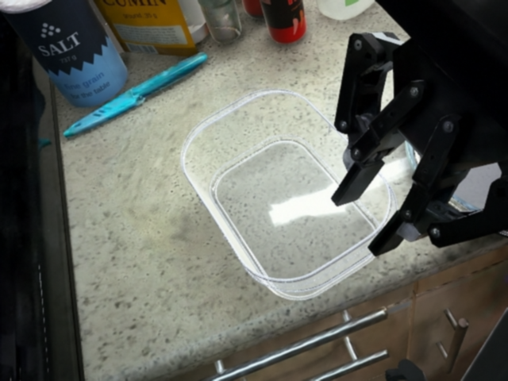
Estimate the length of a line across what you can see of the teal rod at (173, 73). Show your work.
Physical size ~ 9.9 cm
Edges: (133, 96), (206, 55)
Size in pixels = sqrt((206 - 133)**2 + (96 - 55)**2) = 84 px
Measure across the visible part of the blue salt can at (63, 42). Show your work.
Physical size ~ 8.3 cm
Edges: (38, 62), (98, 17)
Size in pixels = sqrt((98 - 38)**2 + (62 - 17)**2) = 75 px
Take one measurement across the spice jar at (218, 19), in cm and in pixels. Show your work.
Physical size ~ 3.9 cm
Edges: (206, 22), (238, 15)
Size in pixels = sqrt((238 - 206)**2 + (22 - 15)**2) = 33 px
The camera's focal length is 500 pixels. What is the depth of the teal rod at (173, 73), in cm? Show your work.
Depth = focal length * physical size / size in pixels = 500 * 9.9 / 84 = 58.9 cm
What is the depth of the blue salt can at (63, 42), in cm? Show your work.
Depth = focal length * physical size / size in pixels = 500 * 8.3 / 75 = 55.3 cm
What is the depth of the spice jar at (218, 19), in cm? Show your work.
Depth = focal length * physical size / size in pixels = 500 * 3.9 / 33 = 59.1 cm
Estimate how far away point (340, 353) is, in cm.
63.4
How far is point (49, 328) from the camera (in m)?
0.387
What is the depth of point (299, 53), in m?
0.575
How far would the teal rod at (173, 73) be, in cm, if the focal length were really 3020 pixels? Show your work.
Depth = focal length * physical size / size in pixels = 3020 * 9.9 / 84 = 355.9 cm
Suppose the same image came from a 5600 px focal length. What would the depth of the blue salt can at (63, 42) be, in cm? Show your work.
Depth = focal length * physical size / size in pixels = 5600 * 8.3 / 75 = 619.7 cm
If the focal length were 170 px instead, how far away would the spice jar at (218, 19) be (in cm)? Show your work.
Depth = focal length * physical size / size in pixels = 170 * 3.9 / 33 = 20.1 cm
